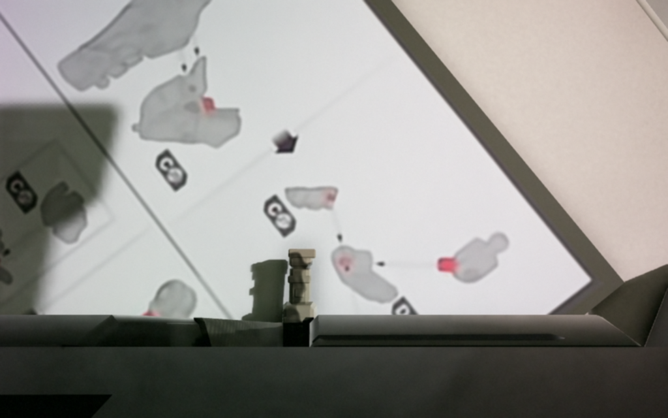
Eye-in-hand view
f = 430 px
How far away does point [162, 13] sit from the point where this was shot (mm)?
118
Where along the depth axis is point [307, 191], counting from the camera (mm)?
115
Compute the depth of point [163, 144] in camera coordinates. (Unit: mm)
116
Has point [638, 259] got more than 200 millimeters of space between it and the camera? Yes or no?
No.
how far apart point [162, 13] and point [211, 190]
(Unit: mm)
51
